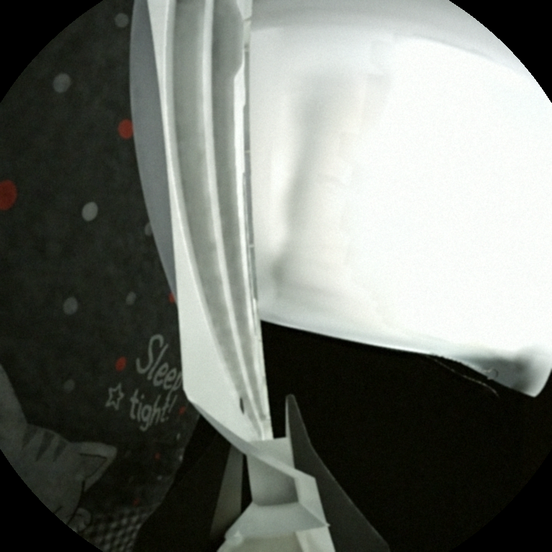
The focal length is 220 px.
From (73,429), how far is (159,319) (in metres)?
0.108

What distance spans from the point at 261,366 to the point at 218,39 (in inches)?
11.53

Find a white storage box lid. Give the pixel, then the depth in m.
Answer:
[175,172], 0.027 m

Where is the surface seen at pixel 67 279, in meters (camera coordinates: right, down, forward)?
(-0.098, 0.002, 0.074)

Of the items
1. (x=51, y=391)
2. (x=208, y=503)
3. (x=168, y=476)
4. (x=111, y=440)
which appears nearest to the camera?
(x=208, y=503)

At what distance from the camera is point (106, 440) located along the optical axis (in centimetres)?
9.8

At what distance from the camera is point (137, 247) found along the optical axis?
0.389 feet

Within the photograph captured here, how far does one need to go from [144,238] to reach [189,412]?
22.8 centimetres

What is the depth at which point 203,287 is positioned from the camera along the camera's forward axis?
4.3 cm

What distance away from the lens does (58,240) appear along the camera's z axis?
6.4 centimetres

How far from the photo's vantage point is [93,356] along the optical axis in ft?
0.309

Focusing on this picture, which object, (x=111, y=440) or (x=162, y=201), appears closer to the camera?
(x=162, y=201)

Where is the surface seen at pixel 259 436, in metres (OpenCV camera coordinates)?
(-0.014, 0.135, 0.155)

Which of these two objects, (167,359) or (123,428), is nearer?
(123,428)

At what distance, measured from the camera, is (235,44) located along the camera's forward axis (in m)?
0.025

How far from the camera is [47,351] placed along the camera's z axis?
0.062 m

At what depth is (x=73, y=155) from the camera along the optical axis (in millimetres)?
58

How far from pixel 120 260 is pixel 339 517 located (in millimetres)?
150
